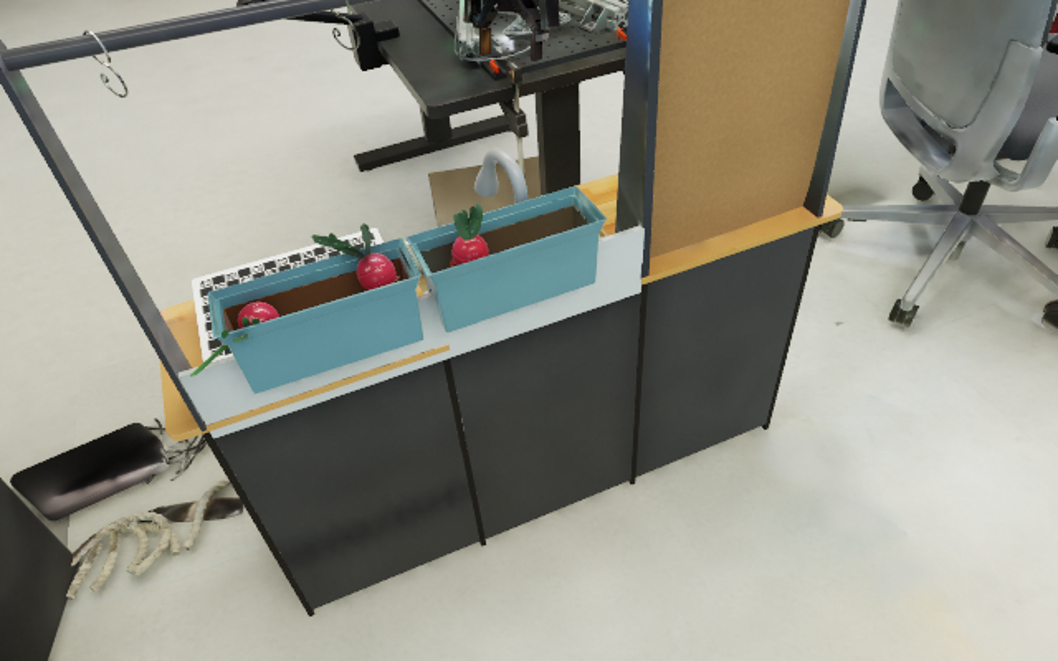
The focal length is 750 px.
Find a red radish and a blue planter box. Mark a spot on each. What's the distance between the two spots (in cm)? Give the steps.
Red radish: pixel (374, 266), depth ≈ 96.6 cm
Blue planter box: pixel (548, 243), depth ≈ 100.2 cm
Difference across the image ≈ 22.8 cm
Depth difference = 100.2 - 96.6 = 3.6 cm
Straight-line distance = √(difference across the image² + depth difference²) = √(22.8² + 3.6²) = 23.1 cm
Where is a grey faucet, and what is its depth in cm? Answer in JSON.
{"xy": [486, 177], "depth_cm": 112.3}
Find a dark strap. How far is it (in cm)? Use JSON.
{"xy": [219, 508], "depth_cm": 159.0}
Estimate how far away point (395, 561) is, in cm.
140.5
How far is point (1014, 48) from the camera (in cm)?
139.5
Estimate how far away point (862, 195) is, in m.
2.275
